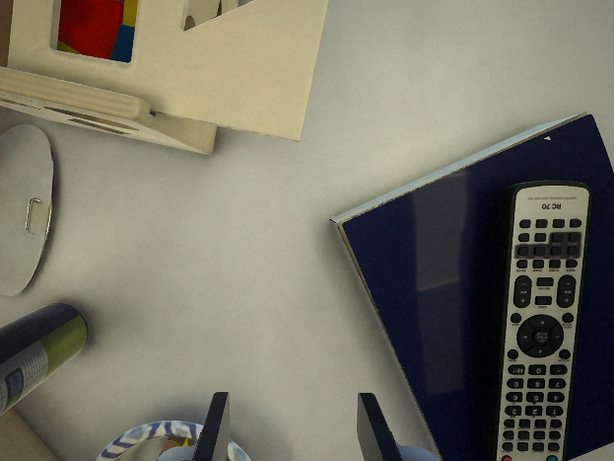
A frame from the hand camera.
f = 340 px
1. Straight-line distance, the spot at <465, 328> to the remote control located at <549, 345>? (in centimeters) Format: JSON
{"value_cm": 4.9}
2. Compute the depth of the remote control located at <549, 345> in camera coordinates. (in centimeters) Format: JSON
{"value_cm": 23.5}
3. Tell me the distance between the camera and the spot at <505, 32>. (in centimeters) Format: JSON
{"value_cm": 28.0}
